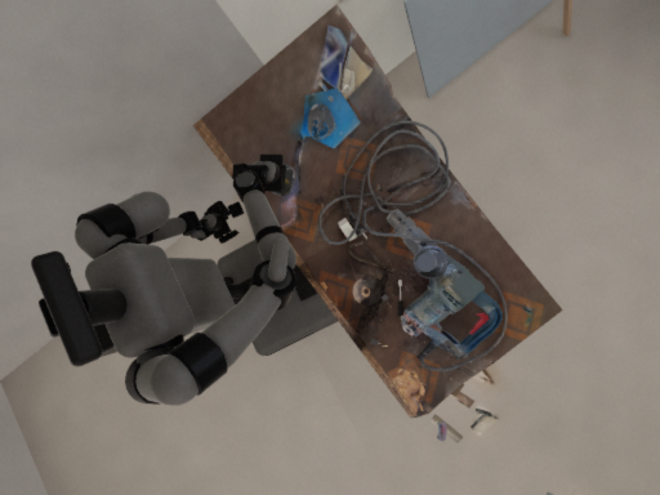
Say how far the blue flat panel near (343, 115) is from the abrasive disc near (360, 294). Use m. Use a full sentence.
Answer:
From the blue flat panel near (343, 115) to the abrasive disc near (360, 294) it is 0.53 m.
Work out which of the spot at pixel (87, 217) and the blue flat panel near (343, 115) is closer to the camera. Use a full sentence.
Answer:
Between the spot at pixel (87, 217) and the blue flat panel near (343, 115), the one more in the foreground is the spot at pixel (87, 217).
Tell me if the grey power cord near (360, 230) is beyond 3 m from the camera.
Answer:
No.
depth check: the abrasive disc near (360, 294) beyond the spot at pixel (206, 280)?
Answer:
Yes.
Need depth of the spot at pixel (343, 53) from the camera. Use m. Use a full sentence.
Answer:
Relative to the camera, the spot at pixel (343, 53) sits at a depth of 1.32 m.
For the log: distance between the spot at pixel (400, 294) and the grey power cord near (360, 230)? Use m. Use a full sentence.
Answer:
A straight line from the spot at pixel (400, 294) to the grey power cord near (360, 230) would be 0.22 m long.
how far away is the spot at pixel (322, 303) from the camera in this shot
Use m. Use a full sentence.
Answer:
The range from the camera to the spot at pixel (322, 303) is 1.85 m.
